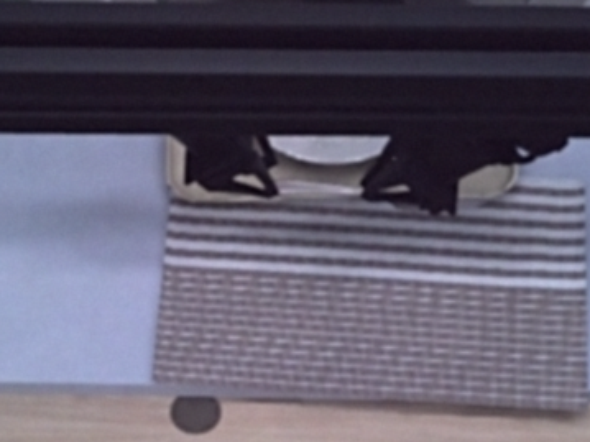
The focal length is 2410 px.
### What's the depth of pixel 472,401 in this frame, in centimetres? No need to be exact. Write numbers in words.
Two hundred forty-six centimetres

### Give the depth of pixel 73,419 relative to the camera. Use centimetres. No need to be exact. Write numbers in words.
Two hundred forty-five centimetres

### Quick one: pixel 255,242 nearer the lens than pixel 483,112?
No

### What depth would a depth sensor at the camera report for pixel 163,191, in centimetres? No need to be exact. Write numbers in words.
Two hundred sixty-one centimetres

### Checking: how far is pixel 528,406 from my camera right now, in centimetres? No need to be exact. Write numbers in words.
Two hundred forty-six centimetres

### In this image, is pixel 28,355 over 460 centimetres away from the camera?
No

